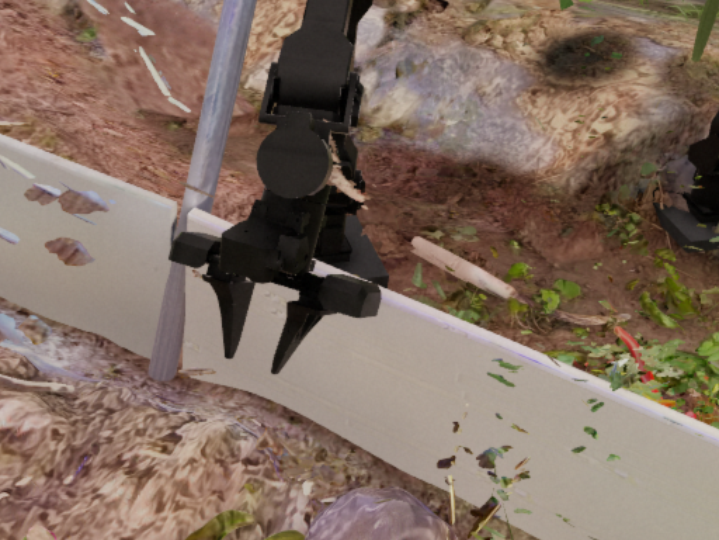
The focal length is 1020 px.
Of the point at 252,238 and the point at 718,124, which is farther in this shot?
the point at 718,124

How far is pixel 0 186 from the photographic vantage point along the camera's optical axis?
1.134 metres

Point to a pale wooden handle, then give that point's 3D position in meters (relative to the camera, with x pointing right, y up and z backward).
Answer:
[496,287], at (0.178, -0.023, -1.330)

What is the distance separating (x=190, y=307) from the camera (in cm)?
107.8

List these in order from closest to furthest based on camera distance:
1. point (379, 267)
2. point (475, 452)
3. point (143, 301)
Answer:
point (475, 452) < point (143, 301) < point (379, 267)

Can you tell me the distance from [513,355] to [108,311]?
483 mm

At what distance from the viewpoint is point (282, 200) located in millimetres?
869

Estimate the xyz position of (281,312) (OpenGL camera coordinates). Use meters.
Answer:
(-0.078, -0.043, -1.016)

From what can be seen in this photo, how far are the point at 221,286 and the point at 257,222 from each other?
69 mm

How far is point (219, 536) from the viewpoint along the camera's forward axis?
0.949 meters

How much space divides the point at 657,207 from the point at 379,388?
66.4cm

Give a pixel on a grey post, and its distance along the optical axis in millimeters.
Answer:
[222, 89], 986 millimeters

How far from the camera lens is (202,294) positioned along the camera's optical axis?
106.0 cm

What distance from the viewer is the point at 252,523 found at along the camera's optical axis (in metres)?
0.952

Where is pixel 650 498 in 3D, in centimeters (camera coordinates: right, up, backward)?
(25.7, -20.1, -90.1)

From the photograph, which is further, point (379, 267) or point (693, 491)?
point (379, 267)

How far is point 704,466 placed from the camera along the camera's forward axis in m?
0.861

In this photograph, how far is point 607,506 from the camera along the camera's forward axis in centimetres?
92.9

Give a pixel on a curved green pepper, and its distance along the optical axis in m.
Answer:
(205,537), 0.942 m

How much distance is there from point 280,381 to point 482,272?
15.45 inches
